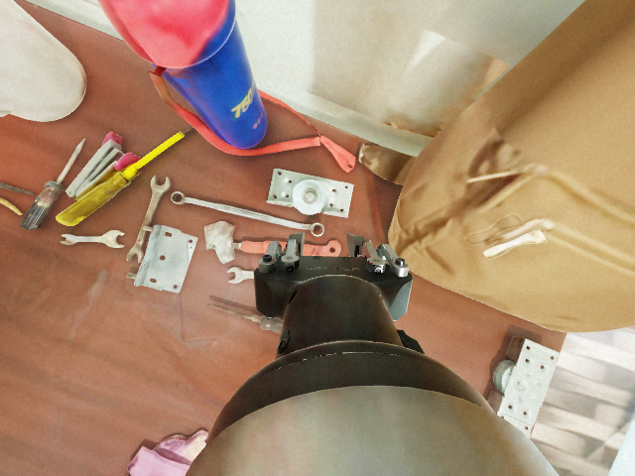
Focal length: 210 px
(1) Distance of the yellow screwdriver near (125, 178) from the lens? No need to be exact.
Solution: 11 inches
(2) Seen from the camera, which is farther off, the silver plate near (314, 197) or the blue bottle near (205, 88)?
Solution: the silver plate
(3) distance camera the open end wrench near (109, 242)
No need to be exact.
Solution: 11 inches
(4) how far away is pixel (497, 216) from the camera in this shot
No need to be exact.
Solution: 7 inches
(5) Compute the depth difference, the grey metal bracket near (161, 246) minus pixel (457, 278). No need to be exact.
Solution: 2 inches
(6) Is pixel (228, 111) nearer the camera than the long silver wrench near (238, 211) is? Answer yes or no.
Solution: yes
